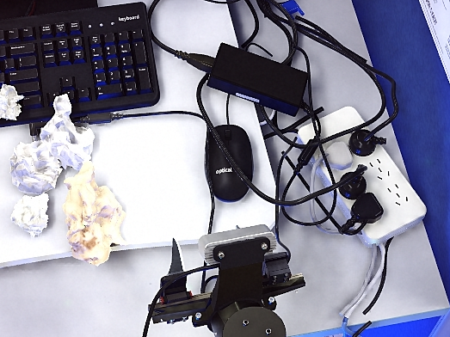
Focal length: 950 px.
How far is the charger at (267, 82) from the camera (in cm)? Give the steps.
Real span ≈ 12.8 cm
Edges: (213, 63), (303, 95)
Span in pixels = sqrt((303 - 213)^2 + (95 - 63)^2) = 96 px
Depth = focal length * real span / span in pixels = 950 * 12.8 / 96 = 126.7 cm
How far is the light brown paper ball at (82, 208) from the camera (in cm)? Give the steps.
Real span ≈ 10.4 cm
Edges: (64, 180), (110, 251)
Span in pixels = sqrt((110 - 64)^2 + (251 - 180)^2) = 85 px
Depth = focal length * real span / span in pixels = 950 * 10.4 / 85 = 116.2 cm
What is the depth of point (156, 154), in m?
1.229
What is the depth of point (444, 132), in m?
1.117
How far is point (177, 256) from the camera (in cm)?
101.5
